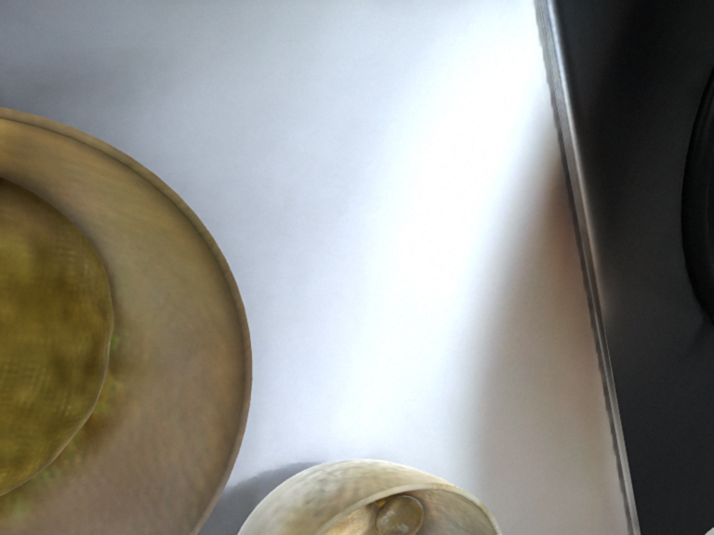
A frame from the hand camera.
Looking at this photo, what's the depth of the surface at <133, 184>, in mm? Depth: 206 mm.
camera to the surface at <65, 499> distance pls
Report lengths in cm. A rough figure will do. It's about 25 cm away.
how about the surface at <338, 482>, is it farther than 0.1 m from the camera Yes
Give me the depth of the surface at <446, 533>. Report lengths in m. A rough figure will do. Depth: 0.32 m.
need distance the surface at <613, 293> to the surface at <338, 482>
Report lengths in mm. About 161 mm, straight-line.
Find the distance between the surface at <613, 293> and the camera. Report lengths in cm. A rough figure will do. The camera is 37 cm from the surface at <613, 293>.
